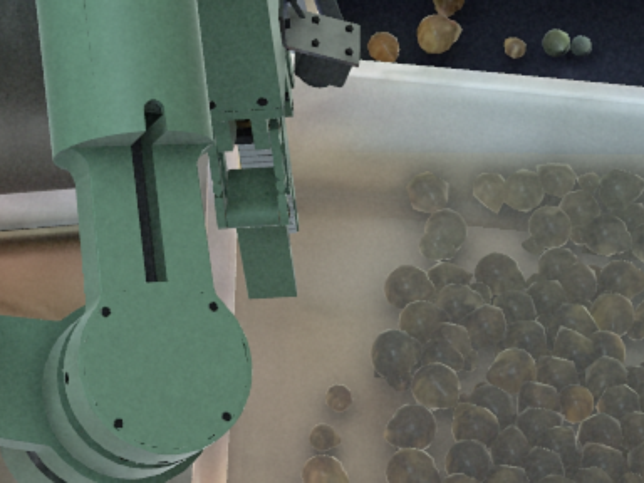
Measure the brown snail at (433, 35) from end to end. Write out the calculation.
Actual size ≈ 2.5 cm
Endpoints: (421, 48), (449, 20)
Size in the image = √((449 - 421)² + (48 - 20)²) = 40 px
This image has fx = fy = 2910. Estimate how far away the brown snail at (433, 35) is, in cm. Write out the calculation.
Depth = focal length · actual size / size in the image = 2910 · 2.5 / 40 = 181.9 cm
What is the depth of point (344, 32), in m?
1.32
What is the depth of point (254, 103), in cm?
128.1
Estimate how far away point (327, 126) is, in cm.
166.9
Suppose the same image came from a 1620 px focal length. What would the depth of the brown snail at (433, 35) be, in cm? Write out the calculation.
Depth = focal length · actual size / size in the image = 1620 · 2.5 / 40 = 101.2 cm
